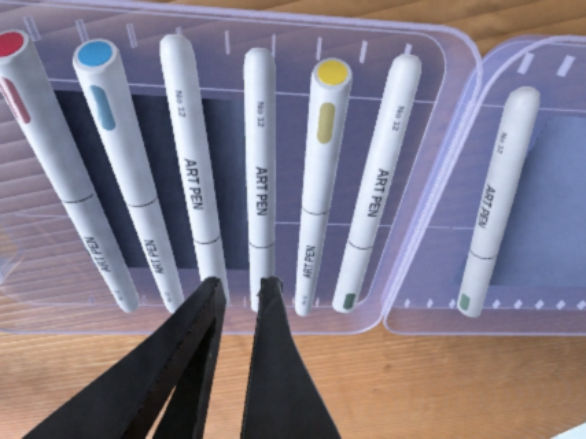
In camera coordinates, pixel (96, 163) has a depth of twelve centimetres.
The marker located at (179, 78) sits nine centimetres from the camera.
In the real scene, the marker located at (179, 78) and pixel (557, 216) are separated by seventeen centimetres, point to point.
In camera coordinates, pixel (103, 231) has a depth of thirteen centimetres.
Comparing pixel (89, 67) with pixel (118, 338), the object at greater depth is pixel (118, 338).
